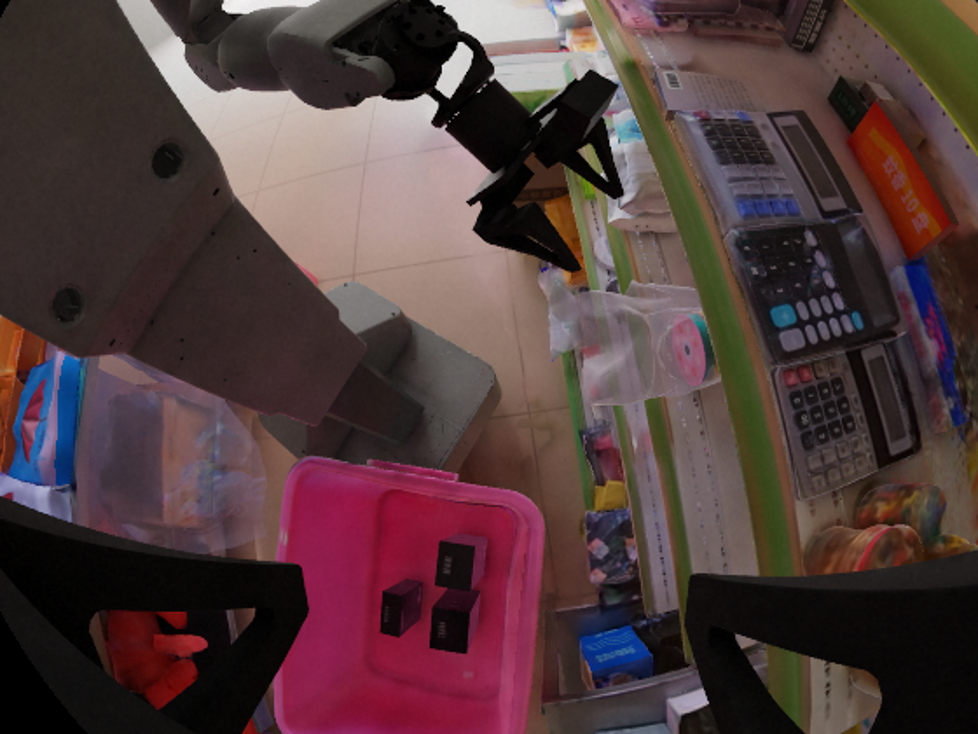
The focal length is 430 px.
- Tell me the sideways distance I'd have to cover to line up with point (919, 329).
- Maybe 38.0 centimeters right.
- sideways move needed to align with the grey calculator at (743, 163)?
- For the grey calculator at (743, 163): 20.6 centimeters right.
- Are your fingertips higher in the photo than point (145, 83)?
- No.
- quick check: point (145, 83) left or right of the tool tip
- Left, no doubt.
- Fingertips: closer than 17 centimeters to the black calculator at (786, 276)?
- No.
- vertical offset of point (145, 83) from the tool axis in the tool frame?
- The gripper should go 21.2 centimeters up.
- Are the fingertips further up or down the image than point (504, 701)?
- In the image, the fingertips appear further up.
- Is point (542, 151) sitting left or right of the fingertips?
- Hmm, right.
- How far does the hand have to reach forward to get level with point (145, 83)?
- Close to 4.1 centimeters.
